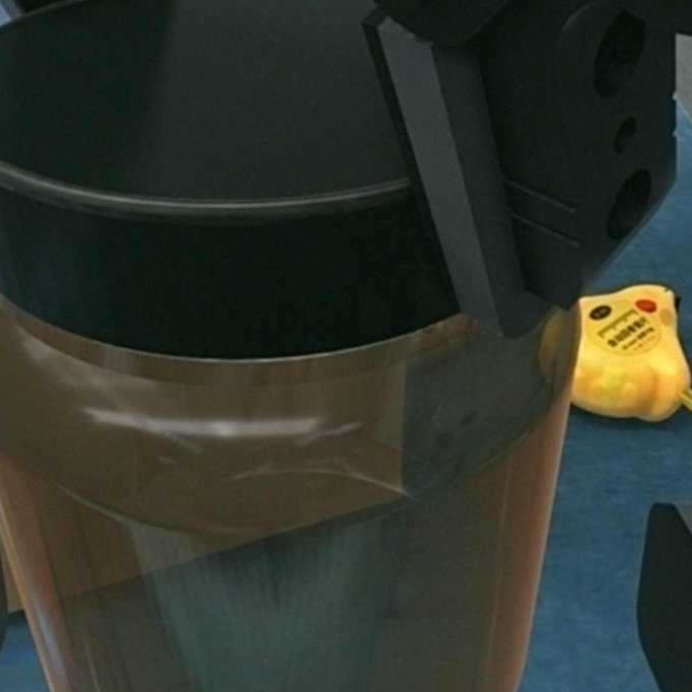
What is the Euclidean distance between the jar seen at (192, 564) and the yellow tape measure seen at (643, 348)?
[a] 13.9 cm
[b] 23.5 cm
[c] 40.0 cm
c
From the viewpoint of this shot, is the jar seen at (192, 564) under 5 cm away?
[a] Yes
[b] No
b
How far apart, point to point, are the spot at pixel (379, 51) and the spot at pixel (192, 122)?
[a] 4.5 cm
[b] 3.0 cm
b
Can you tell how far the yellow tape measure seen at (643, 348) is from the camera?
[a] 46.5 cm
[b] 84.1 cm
a
